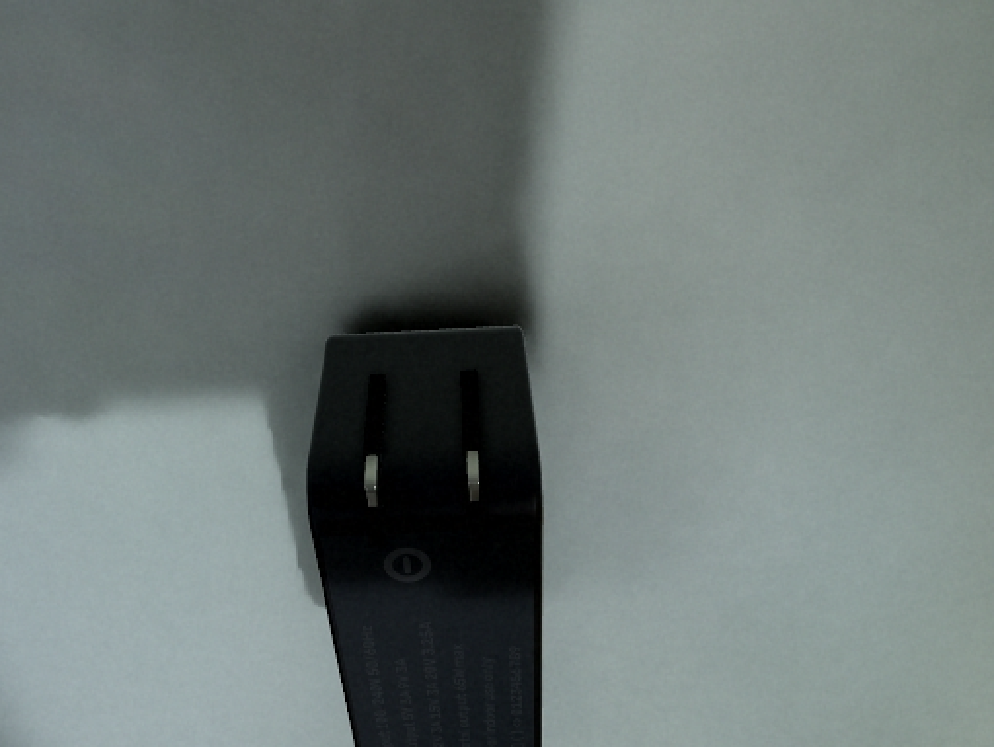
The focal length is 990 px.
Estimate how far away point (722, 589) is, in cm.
19.3
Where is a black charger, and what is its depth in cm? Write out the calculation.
Pixel: (427, 595)
Opposite edges: (315, 555), (543, 544)
Size in the image = √((543 − 315)² + (555 − 544)²) = 228 px
Actual size ≈ 2.9 cm
Depth = focal length × actual size ÷ size in the image = 990 × 2.9 ÷ 228 = 12.6 cm
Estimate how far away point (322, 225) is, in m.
0.141
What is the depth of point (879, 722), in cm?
22.3
